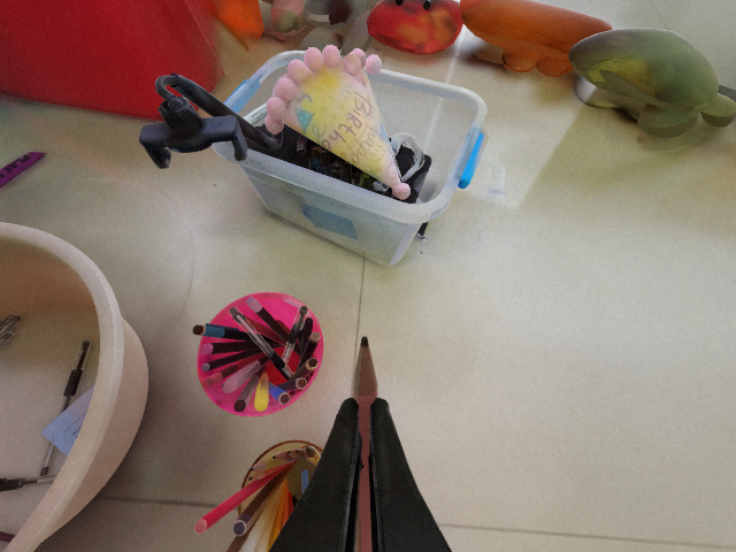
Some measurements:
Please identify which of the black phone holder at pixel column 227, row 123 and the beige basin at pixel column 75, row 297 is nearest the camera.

The black phone holder

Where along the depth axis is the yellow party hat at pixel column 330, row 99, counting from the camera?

About 34.2 cm

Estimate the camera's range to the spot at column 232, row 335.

About 30.3 cm

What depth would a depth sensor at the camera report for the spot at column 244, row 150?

About 26.1 cm

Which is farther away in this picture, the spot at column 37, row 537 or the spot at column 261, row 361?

The spot at column 261, row 361

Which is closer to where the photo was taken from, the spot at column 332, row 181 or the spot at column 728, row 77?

The spot at column 332, row 181

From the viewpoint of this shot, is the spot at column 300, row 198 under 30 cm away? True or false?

False

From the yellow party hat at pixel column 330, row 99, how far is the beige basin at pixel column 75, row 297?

About 42.0 cm

